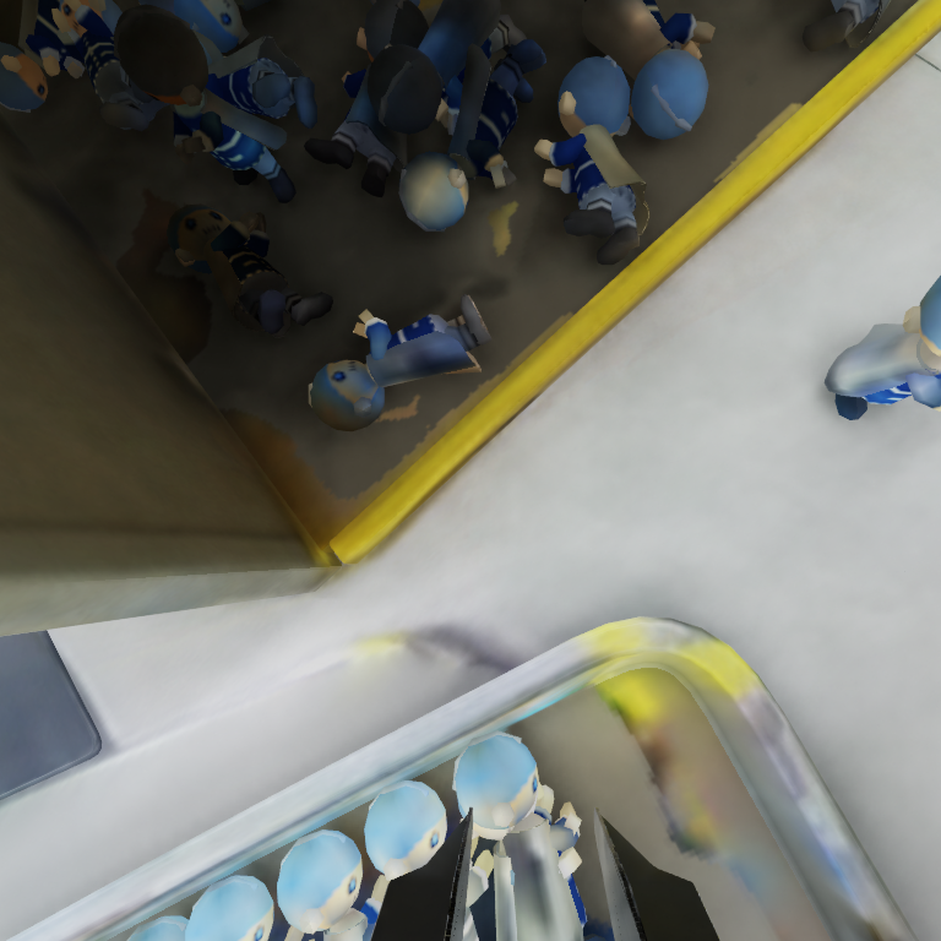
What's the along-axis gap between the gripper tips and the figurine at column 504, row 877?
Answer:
2.2 cm
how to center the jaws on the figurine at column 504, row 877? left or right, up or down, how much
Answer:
0.7 cm left; 2.9 cm down
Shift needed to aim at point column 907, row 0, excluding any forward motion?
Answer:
12.7 cm right; 24.0 cm up
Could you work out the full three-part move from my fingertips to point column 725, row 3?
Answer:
7.1 cm right; 25.0 cm up; 5.3 cm forward
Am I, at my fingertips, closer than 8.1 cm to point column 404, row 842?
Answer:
yes
